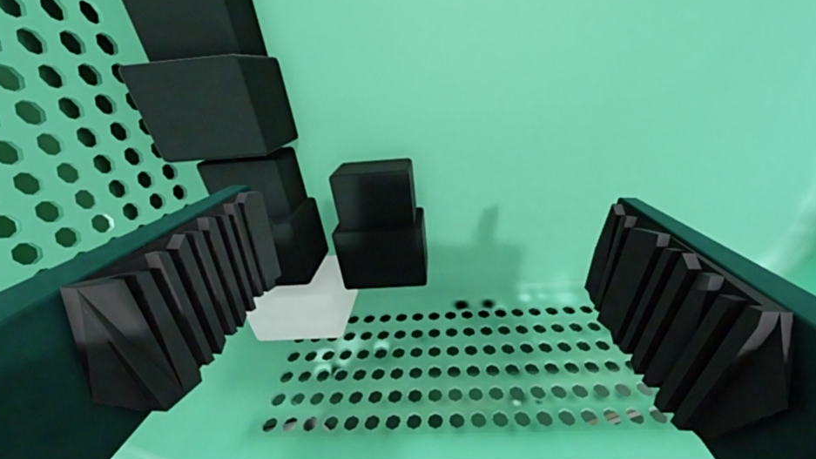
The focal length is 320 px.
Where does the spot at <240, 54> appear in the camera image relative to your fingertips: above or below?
above
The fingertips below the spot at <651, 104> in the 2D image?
yep
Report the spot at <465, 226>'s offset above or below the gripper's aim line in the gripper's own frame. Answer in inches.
1.5 in down
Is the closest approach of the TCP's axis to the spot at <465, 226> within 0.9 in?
nope
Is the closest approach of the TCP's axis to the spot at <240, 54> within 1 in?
nope
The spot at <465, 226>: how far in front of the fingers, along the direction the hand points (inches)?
approximately 4.1 in
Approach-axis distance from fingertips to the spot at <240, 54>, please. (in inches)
approximately 2.9 in
